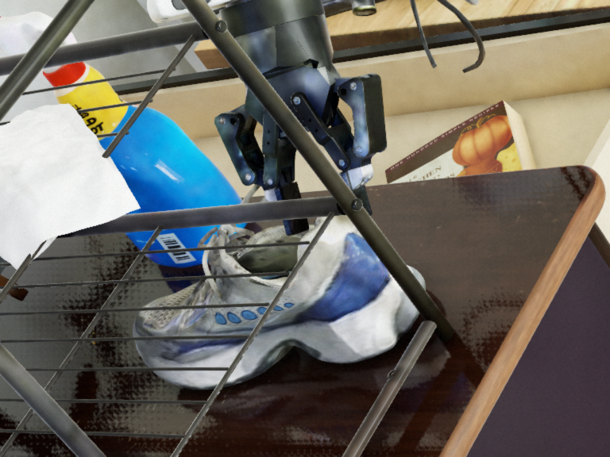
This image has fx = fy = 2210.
Let me know the depth of the black metal shoe rack near [252, 77].
(a) 151 centimetres
(b) 76 centimetres
Answer: (a) 151 centimetres
Which of pixel [119, 293] and pixel [588, 362] is at the front, depth-wise?
(a) pixel [588, 362]
(b) pixel [119, 293]
Answer: (a) pixel [588, 362]
Looking at this photo, what's the depth of pixel [117, 229]?
(a) 343 centimetres
(b) 176 centimetres
(c) 668 centimetres
(d) 1301 centimetres
Answer: (b) 176 centimetres
